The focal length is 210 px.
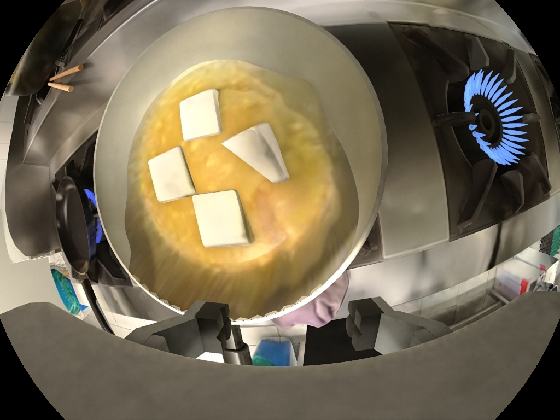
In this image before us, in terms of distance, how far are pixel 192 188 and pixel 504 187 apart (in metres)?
0.438

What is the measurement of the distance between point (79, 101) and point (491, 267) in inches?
29.12

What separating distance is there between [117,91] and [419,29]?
1.207ft

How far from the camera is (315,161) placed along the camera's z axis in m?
0.173

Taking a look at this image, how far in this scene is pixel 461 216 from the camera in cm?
18.9

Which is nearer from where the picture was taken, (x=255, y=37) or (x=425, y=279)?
(x=255, y=37)

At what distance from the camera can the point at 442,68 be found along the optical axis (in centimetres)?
17.4

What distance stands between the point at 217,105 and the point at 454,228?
0.308 metres

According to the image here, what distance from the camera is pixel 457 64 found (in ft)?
0.485

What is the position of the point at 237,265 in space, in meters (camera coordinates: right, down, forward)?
(-0.042, 0.055, 0.197)

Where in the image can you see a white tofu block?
[168,181]

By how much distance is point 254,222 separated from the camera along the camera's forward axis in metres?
0.189

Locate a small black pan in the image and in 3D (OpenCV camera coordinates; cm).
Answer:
(77,232), at (-42.5, 4.8, 28.4)

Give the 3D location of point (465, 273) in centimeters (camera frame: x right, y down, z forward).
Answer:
(25.6, 8.7, 19.5)

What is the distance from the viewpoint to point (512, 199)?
6.56 inches

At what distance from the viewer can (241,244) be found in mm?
182

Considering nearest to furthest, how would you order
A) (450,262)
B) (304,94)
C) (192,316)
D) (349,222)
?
(192,316), (349,222), (304,94), (450,262)

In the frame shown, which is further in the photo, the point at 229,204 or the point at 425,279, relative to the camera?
the point at 425,279

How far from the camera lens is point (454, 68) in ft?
0.518
